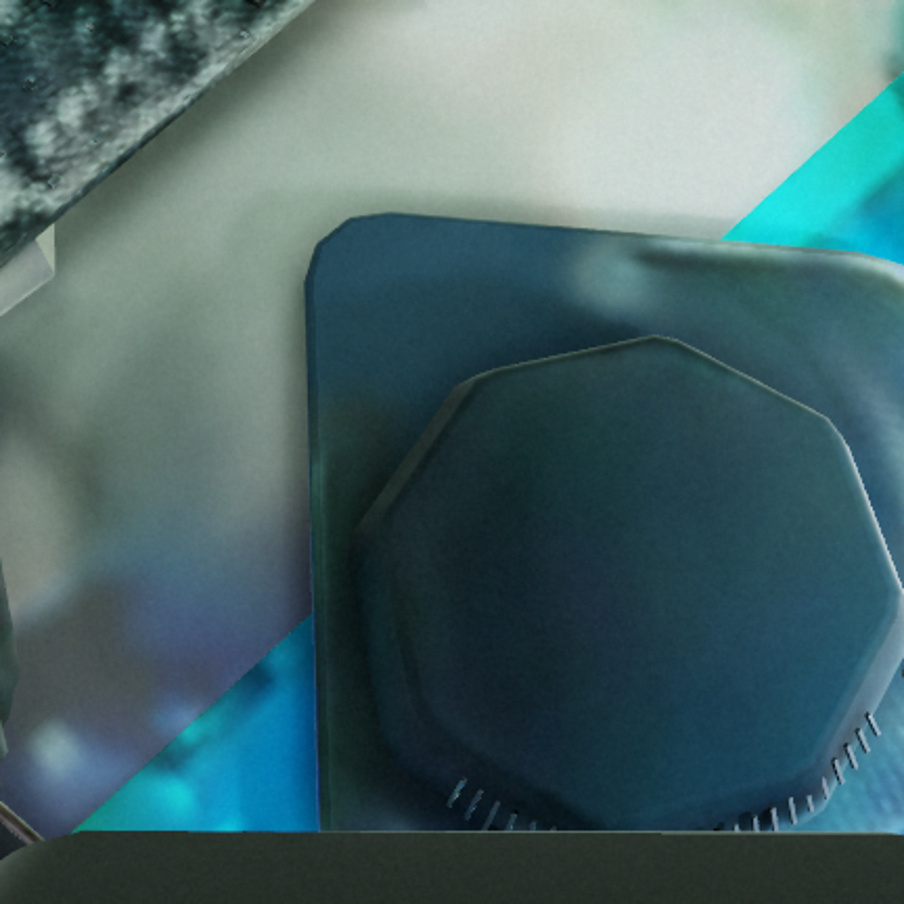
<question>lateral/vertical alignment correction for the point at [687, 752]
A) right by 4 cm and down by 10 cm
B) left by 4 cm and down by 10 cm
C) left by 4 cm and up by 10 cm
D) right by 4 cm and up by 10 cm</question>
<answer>A)</answer>
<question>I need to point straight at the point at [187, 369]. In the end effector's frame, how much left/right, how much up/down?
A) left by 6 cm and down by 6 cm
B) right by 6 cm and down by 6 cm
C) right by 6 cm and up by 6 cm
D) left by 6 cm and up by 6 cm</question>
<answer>A)</answer>
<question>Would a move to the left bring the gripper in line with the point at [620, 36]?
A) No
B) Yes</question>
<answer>A)</answer>
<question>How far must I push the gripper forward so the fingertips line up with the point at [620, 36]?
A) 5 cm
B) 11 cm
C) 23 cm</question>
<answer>C)</answer>
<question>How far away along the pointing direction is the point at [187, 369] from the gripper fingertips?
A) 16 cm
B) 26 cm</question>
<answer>A)</answer>
